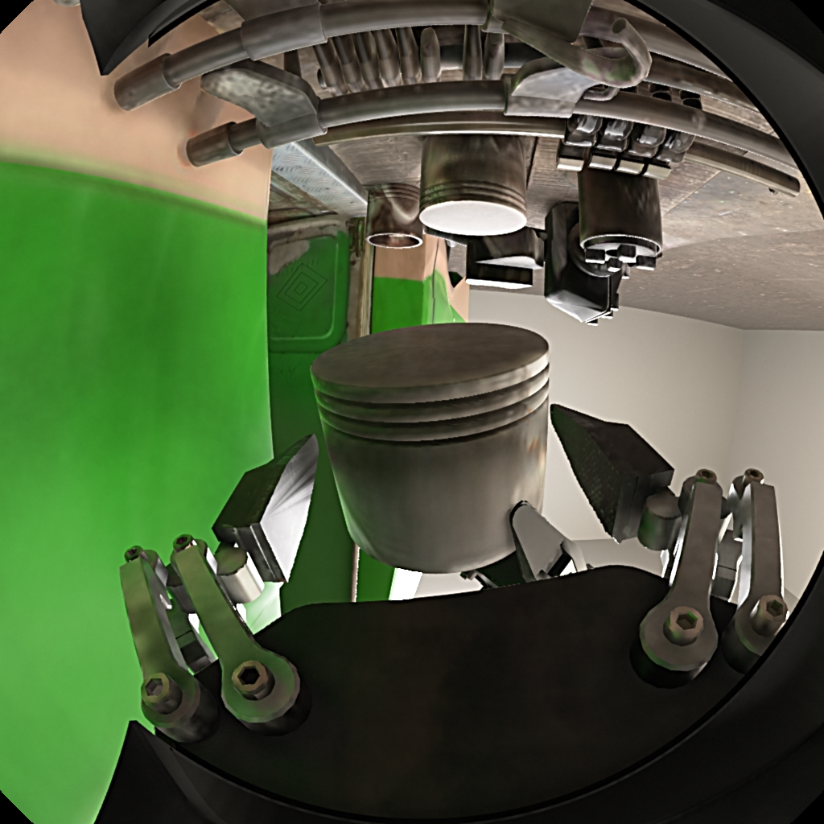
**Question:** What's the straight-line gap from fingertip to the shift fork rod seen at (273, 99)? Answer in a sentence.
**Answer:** Measured from the fingertips, the shift fork rod seen at (273, 99) is 14.4 cm away.

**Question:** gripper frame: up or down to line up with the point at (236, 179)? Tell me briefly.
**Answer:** Shift up.

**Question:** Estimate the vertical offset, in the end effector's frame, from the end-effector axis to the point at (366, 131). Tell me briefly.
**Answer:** Go 14.3 cm up.

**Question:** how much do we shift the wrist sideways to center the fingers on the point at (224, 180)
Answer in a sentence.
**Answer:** The arm's lateral step to align the jaws with the point at (224, 180) is 10.9 cm to the left.

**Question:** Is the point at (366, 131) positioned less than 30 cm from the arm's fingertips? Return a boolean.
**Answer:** true

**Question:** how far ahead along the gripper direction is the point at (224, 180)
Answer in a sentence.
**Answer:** Depth-wise, along the approach, the point at (224, 180) lies in front of the fingers by 7.3 cm.

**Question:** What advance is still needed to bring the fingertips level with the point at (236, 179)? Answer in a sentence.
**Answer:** Ignoring sideways offset, the point at (236, 179) is ahead of the fingertips along the tool axis by 8.4 cm.

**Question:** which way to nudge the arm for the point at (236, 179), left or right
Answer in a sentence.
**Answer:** From the hand's current position, the point at (236, 179) is to the left.

